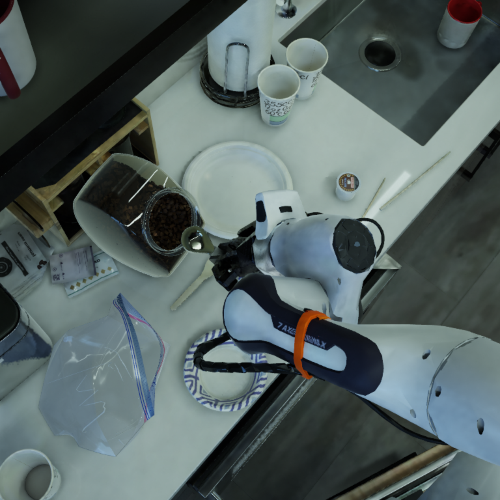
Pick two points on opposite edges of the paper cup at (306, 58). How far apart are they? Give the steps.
Physical size ≈ 11.0 cm
Edges: (302, 38), (314, 89)
Size in the image = sqrt((314 - 302)^2 + (89 - 38)^2) = 52 px
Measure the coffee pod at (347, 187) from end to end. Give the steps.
Physical size ≈ 5.9 cm
Edges: (347, 200), (349, 171)
Size in the image = sqrt((349 - 347)^2 + (200 - 171)^2) = 29 px
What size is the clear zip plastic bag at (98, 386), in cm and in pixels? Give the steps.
Physical size ≈ 25.1 cm
Edges: (52, 431), (156, 332)
Size in the image = sqrt((156 - 52)^2 + (431 - 332)^2) = 144 px
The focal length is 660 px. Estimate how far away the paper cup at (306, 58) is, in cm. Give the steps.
Depth = focal length * physical size / size in the image = 660 * 11.0 / 52 = 139.6 cm
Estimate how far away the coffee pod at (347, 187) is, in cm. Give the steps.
Depth = focal length * physical size / size in the image = 660 * 5.9 / 29 = 134.3 cm
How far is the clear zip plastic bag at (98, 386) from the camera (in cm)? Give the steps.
Depth = focal length * physical size / size in the image = 660 * 25.1 / 144 = 115.0 cm
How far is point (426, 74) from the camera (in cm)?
171.1
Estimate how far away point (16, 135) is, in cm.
65.0
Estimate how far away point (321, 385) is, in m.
2.083
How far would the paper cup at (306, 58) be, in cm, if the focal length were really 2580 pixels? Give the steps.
Depth = focal length * physical size / size in the image = 2580 * 11.0 / 52 = 545.8 cm
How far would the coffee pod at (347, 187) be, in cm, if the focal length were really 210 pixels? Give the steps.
Depth = focal length * physical size / size in the image = 210 * 5.9 / 29 = 42.7 cm
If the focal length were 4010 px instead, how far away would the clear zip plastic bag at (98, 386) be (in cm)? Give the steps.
Depth = focal length * physical size / size in the image = 4010 * 25.1 / 144 = 699.0 cm
